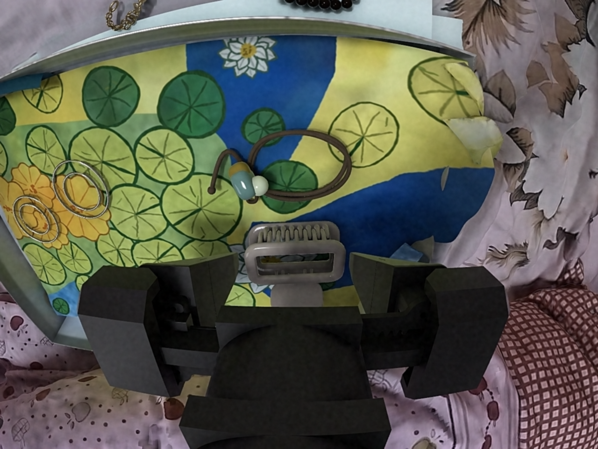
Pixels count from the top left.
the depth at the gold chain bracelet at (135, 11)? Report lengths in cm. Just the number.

12.0

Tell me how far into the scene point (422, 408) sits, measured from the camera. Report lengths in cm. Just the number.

18.2

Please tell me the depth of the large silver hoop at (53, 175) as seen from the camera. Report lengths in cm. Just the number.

16.8

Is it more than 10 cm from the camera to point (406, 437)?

Yes

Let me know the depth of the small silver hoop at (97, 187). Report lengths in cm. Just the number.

17.9

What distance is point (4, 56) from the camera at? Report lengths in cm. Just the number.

11.9

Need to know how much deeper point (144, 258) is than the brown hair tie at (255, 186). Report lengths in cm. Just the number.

5.6

